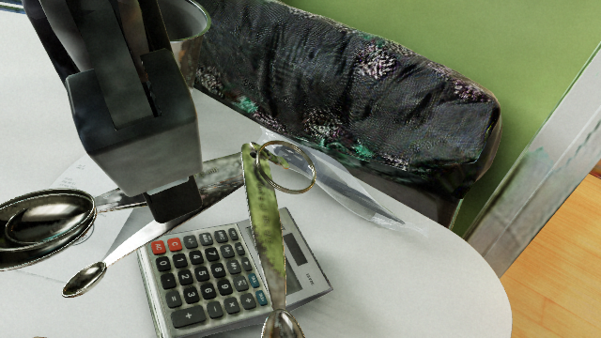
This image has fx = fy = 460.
The vector from the metal spoons located at <254, 164> to the dark floral cushion located at <364, 78> has a length of 30.4 inches.
In this photo, of the metal spoons located at <254, 164> and the point at <83, 304>, the one closer to the camera is the metal spoons located at <254, 164>.
In this image, the depth of the point at <552, 283> is roughly 65.1 inches.
The image puts the point at <521, 156> at a depth of 39.5 inches.
The direct distance between the point at <521, 156> and the point at <14, 297> works out to 38.0 inches.
Of the dark floral cushion located at <364, 78> and the point at <252, 171>, the camera is closer to the point at <252, 171>.
Along the camera's viewing axis, the point at <14, 297> is 13.6 inches out.
